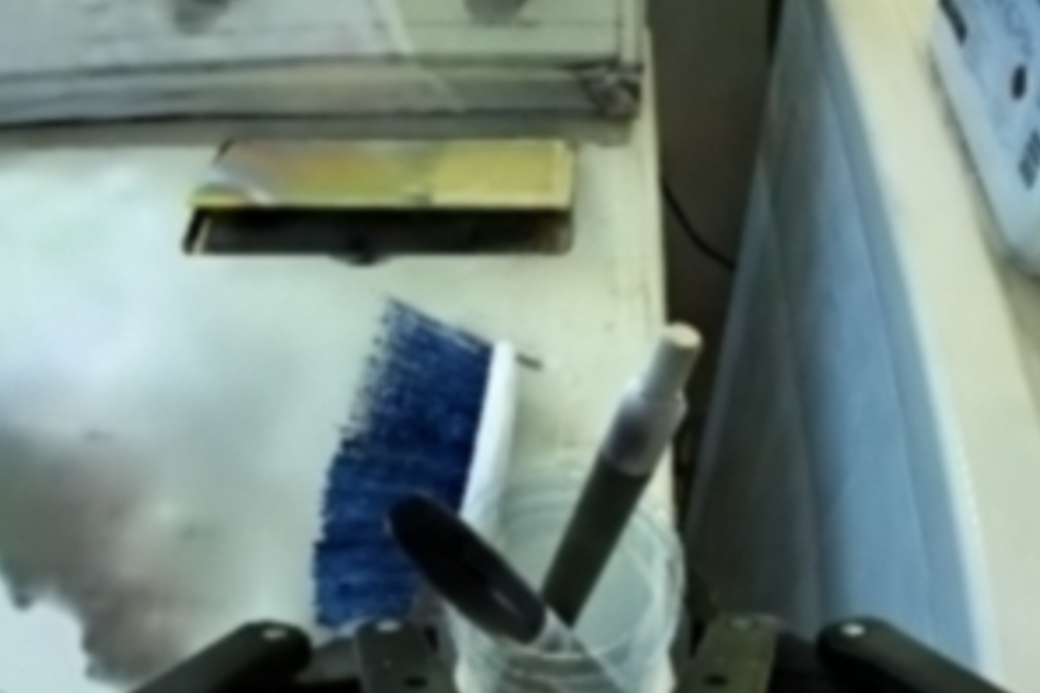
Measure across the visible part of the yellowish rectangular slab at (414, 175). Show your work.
True size ≈ 21.5 cm
Opposite edges: (207, 175), (573, 175)
Size in pixels = 573 - 207 = 366 px
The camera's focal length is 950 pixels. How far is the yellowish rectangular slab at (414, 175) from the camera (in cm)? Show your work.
Depth = focal length · true size / size in pixels = 950 · 21.5 / 366 = 55.8 cm
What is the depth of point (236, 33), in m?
0.545
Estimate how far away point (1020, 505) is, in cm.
30.6
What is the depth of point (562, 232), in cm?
52.8
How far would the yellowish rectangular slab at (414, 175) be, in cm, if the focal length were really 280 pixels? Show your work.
Depth = focal length · true size / size in pixels = 280 · 21.5 / 366 = 16.4 cm
